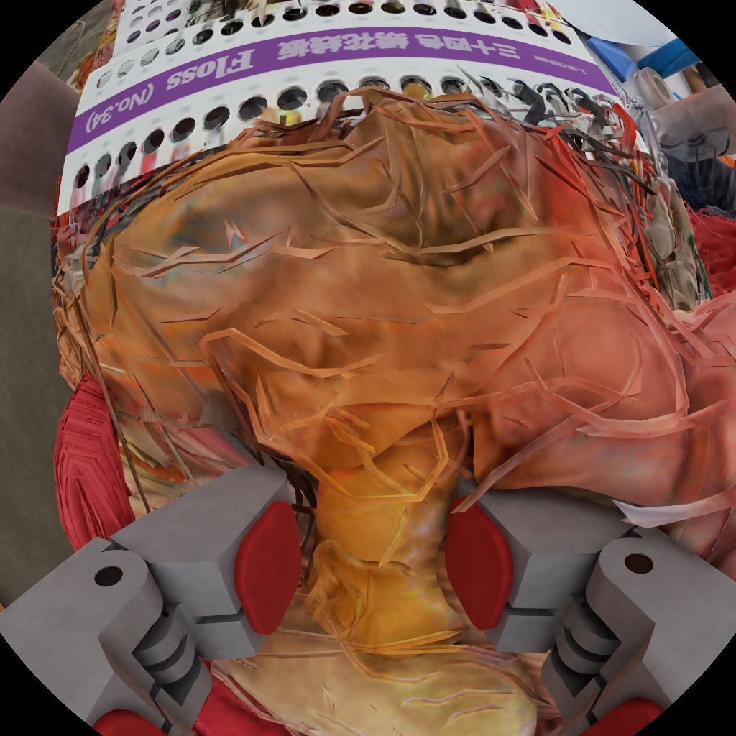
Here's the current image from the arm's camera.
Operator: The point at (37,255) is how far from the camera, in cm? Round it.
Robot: 56 centimeters
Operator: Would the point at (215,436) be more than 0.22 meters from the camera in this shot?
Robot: Nope
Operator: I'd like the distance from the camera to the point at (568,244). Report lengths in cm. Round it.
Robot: 6 centimeters
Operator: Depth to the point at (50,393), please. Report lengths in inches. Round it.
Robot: 26 inches
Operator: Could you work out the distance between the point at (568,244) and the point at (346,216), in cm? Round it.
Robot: 5 centimeters
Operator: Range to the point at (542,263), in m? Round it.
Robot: 0.06 meters
